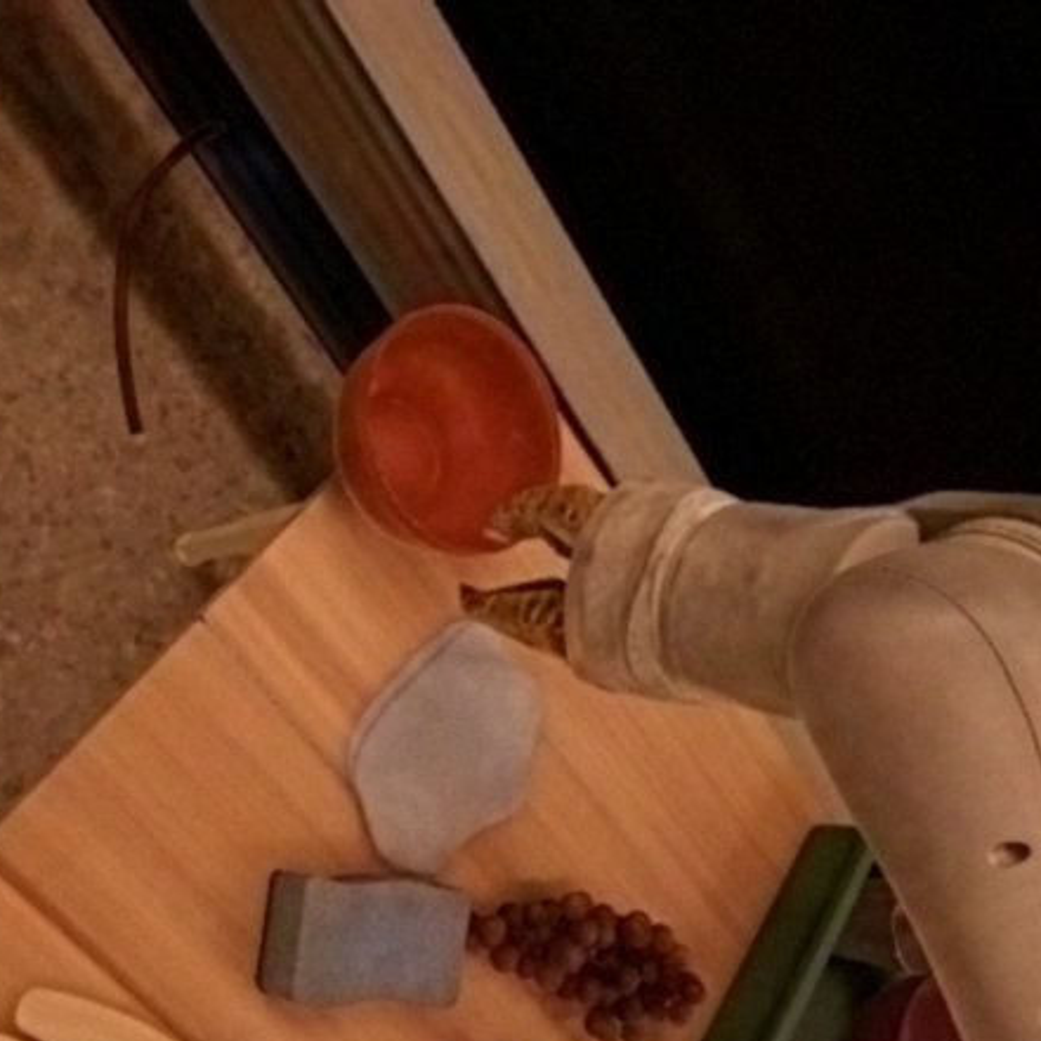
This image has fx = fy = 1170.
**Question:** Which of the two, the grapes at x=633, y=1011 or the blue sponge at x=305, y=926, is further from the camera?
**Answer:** the grapes

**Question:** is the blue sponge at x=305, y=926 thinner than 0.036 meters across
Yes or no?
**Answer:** no

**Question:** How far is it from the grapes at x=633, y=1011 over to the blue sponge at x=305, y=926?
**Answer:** around 0.248 meters

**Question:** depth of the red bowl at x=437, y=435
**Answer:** around 0.734 meters

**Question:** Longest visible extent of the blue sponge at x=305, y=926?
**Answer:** around 0.116 meters

